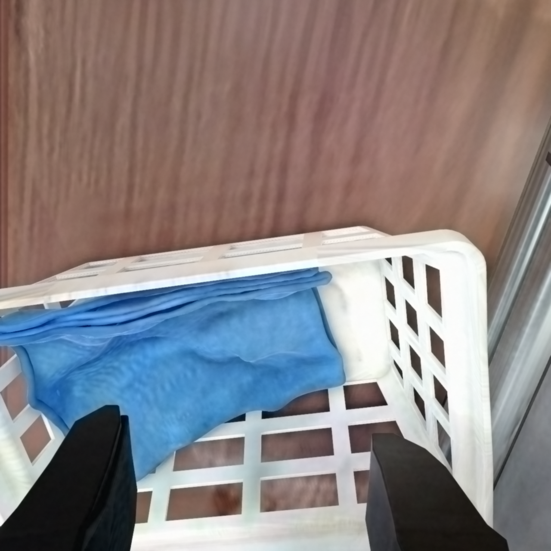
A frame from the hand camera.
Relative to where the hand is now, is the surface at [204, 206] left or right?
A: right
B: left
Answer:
B: left
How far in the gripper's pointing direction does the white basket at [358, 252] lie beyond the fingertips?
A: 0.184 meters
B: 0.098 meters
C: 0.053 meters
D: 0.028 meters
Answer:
D: 0.028 meters
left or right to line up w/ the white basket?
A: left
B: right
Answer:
B: right
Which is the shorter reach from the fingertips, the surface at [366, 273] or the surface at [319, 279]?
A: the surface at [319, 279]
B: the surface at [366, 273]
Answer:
A: the surface at [319, 279]
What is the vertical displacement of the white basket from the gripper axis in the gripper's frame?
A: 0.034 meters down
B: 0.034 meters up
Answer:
B: 0.034 meters up
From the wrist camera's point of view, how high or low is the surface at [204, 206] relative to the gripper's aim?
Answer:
0.017 meters up
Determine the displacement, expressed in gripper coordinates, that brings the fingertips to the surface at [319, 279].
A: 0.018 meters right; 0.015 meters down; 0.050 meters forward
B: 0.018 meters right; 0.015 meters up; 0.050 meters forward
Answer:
B: 0.018 meters right; 0.015 meters up; 0.050 meters forward
